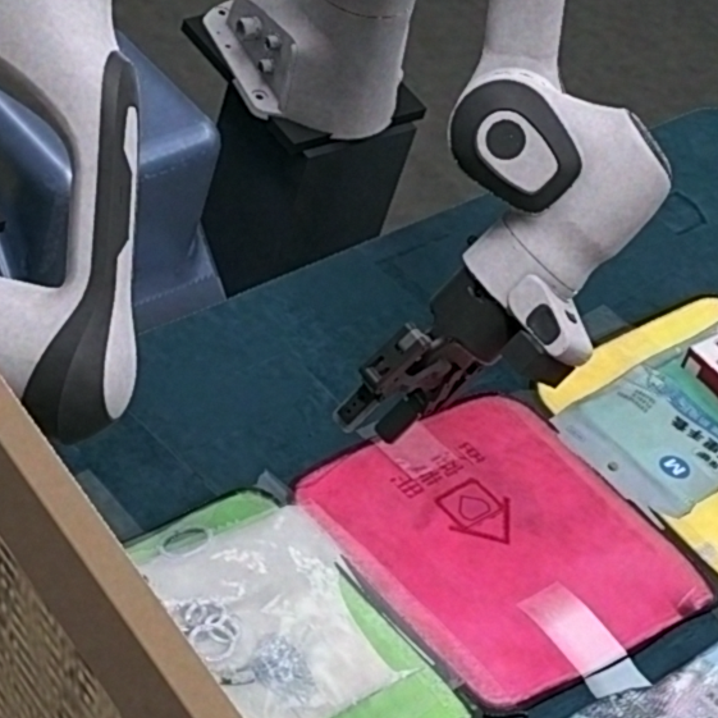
Q1. Camera-to-flat plastic packet at <699, 440> range? No need to be exact.
A1. The distance between the lens and the flat plastic packet at <699, 440> is 2.4 m.

Q2. Camera-to-point <291, 92> range? No need to be exact.
A2. The distance between the lens and point <291, 92> is 2.6 m.

Q3. Camera-to-point <214, 183> range? No need to be exact.
A3. The distance between the lens and point <214, 183> is 2.7 m.

Q4. Camera-to-point <79, 364> range? No need to be exact.
A4. The distance between the lens and point <79, 364> is 1.7 m.

Q5. Camera-to-point <668, 339> range? No need to be exact.
A5. The distance between the lens and point <668, 339> is 2.5 m.

Q6. Camera-to-point <7, 220> range? No need to be exact.
A6. The distance between the lens and point <7, 220> is 2.5 m.

Q7. Need depth of point <327, 59> from the camera. No need to be exact.
A7. The camera is separated from point <327, 59> by 2.5 m.

Q8. How far into the scene is point <14, 274>, counting from the camera? No need to be exact.
A8. Point <14, 274> is at a depth of 2.5 m.

